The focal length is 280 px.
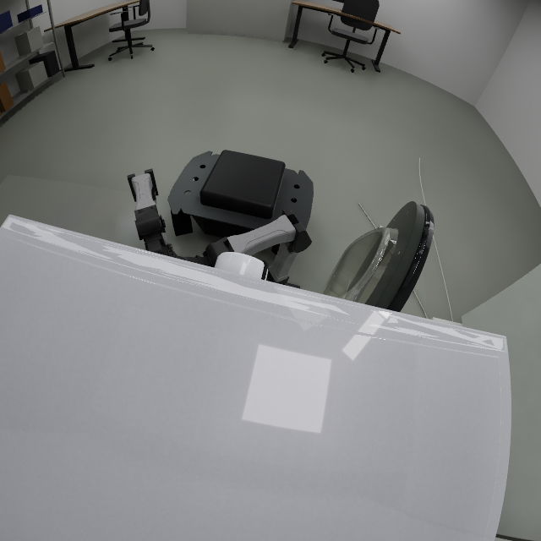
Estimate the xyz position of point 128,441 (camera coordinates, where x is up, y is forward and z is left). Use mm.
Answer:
(-116, 146, 96)

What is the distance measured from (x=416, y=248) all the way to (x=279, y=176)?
77.0 cm

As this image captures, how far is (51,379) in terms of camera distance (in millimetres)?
153

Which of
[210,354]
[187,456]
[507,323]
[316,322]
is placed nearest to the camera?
[187,456]

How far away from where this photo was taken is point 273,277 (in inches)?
39.97

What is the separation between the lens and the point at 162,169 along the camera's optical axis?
1453 millimetres

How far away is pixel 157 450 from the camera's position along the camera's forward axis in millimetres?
147

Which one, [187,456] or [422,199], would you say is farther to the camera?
[422,199]

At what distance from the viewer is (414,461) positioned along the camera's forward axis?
16.0 centimetres

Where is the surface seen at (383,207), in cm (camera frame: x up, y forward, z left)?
(37.6, 152.9, -67.4)

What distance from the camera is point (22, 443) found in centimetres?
12.0

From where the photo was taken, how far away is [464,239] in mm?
1527

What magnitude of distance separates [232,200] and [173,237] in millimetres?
390

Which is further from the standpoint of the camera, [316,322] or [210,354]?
[316,322]

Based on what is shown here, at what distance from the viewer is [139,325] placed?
0.619 feet

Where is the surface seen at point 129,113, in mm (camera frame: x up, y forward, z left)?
(1242, 1749, 1115)

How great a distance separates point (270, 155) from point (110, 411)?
1684 mm

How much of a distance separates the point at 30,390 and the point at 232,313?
0.595 ft

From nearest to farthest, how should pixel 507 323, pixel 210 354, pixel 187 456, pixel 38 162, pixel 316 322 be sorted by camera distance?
pixel 187 456, pixel 210 354, pixel 316 322, pixel 507 323, pixel 38 162

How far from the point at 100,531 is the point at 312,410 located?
185 millimetres

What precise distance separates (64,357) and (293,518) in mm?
204

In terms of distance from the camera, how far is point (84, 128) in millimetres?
1622

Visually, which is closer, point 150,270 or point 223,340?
point 223,340
